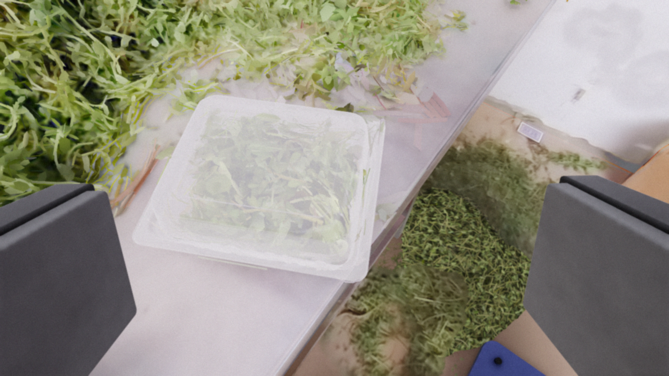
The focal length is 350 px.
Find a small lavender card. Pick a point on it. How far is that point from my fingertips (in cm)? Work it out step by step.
Where the fingertips would meet: at (329, 251), depth ~ 6.6 cm
Small lavender card: at (530, 130), depth ~ 127.2 cm
Forward = object depth - fingertip depth = 127.2 - 6.6 = 120.6 cm
Right of the fingertips ~ 72.2 cm
Down from the fingertips ~ -22.2 cm
Straight-line distance = sqrt(forward**2 + right**2 + down**2) = sqrt(120.6**2 + 72.2**2 + (-22.2)**2) = 142.3 cm
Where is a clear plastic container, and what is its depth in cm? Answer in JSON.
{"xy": [292, 216], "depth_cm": 17.6}
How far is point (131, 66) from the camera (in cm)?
31.7
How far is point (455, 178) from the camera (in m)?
1.147
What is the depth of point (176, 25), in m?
0.342
